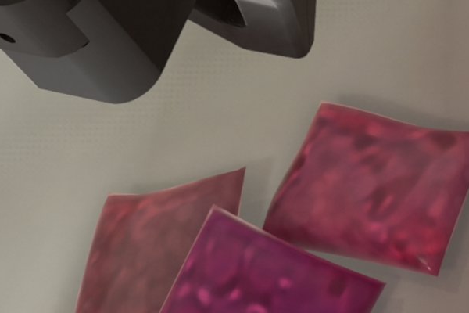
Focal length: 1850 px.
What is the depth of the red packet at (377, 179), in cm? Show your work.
Physical size ≈ 3.1 cm
Edges: (361, 259), (390, 118)
Apparent size = √((390 - 361)² + (259 - 118)²) = 144 px
Depth = focal length × physical size / apparent size = 1850 × 3.1 / 144 = 39.8 cm
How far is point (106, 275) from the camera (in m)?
0.41
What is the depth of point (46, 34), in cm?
23.6
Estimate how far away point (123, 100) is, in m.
0.25
